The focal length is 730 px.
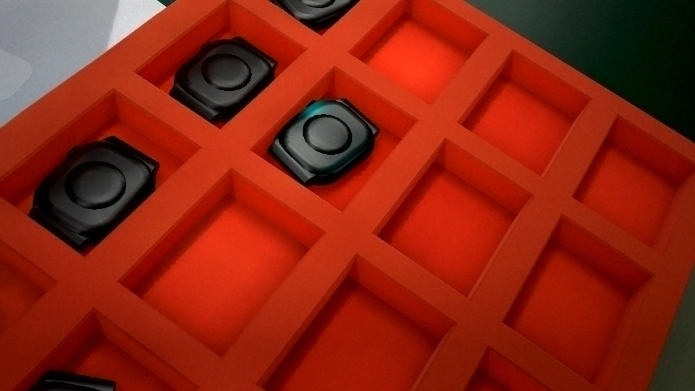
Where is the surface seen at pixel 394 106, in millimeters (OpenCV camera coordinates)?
(24, -45, 370)

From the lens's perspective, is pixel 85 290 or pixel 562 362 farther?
pixel 562 362

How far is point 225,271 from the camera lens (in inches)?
12.45

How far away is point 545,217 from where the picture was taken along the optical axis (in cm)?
35.2

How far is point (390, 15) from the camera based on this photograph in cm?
41.4

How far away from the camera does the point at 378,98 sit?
37.2 centimetres

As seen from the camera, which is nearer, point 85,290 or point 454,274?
point 85,290

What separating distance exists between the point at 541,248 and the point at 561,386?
66 mm

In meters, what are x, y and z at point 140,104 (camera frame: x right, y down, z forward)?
(-0.094, -0.041, 0.332)

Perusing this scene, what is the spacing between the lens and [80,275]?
0.281 metres

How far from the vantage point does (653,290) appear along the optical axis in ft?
1.124

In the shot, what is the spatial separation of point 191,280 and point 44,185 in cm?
7.3

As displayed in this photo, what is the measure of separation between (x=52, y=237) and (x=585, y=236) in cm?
24.2

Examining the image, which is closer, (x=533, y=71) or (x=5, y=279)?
(x=5, y=279)

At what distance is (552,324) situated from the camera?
13.41 inches

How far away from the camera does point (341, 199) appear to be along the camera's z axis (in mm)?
352

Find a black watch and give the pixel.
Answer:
[303,142]

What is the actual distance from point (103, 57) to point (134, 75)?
0.057 feet
